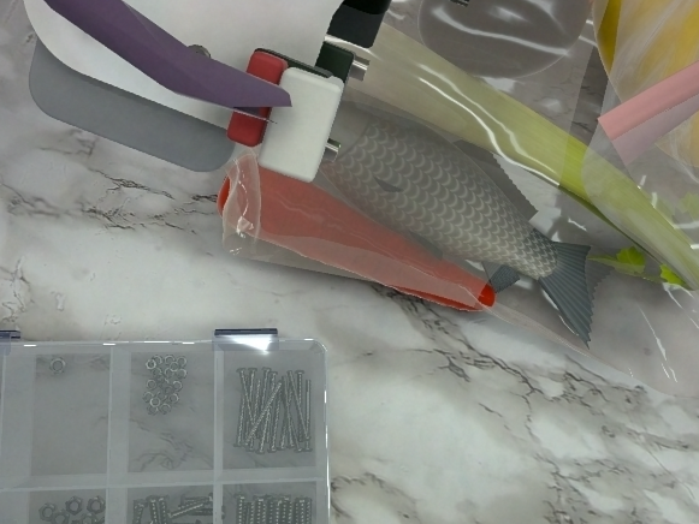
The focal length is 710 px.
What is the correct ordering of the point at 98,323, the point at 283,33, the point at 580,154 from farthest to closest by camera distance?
1. the point at 98,323
2. the point at 580,154
3. the point at 283,33

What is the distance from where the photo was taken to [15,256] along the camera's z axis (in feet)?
1.23

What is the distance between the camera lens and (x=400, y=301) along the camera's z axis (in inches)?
15.42

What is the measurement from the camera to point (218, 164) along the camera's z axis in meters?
0.14

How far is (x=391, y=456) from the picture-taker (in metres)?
0.38

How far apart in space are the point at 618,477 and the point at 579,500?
0.084 feet

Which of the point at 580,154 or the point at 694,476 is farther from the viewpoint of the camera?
the point at 694,476

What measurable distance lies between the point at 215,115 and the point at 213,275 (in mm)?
257

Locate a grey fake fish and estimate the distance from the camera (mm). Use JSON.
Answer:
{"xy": [532, 258], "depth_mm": 382}

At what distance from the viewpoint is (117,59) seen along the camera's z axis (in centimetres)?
13.1

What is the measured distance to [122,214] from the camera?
15.11 inches

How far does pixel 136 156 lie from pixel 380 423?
0.642 ft

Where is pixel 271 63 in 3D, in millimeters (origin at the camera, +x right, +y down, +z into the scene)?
(-12, -31, 112)

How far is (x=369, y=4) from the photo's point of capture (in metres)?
0.17

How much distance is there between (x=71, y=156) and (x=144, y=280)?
79 mm

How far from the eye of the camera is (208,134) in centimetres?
13.8

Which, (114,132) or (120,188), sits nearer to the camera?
(114,132)

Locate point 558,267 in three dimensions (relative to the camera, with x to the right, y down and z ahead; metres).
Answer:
(0.113, 0.003, 0.388)
